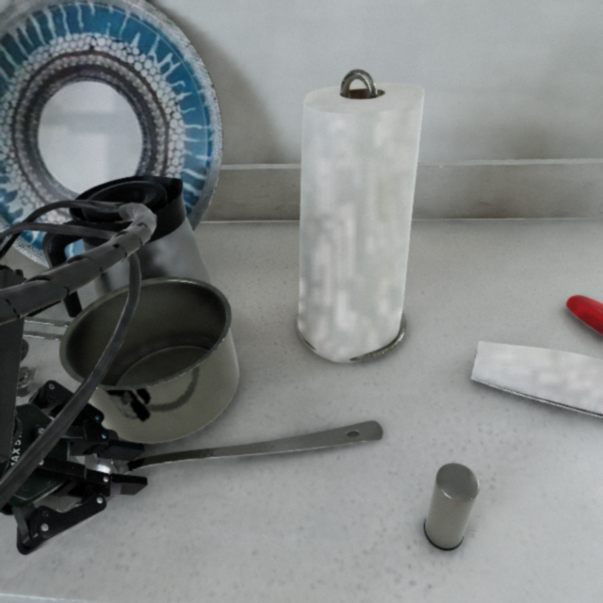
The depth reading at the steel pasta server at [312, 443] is 45.4 centimetres.
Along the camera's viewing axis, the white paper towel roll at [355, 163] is 40.7 centimetres out.
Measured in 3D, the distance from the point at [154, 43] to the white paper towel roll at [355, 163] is 45.3 centimetres.
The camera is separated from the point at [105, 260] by 15.0 centimetres.
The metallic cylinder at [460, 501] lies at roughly 32.6 centimetres from the camera.
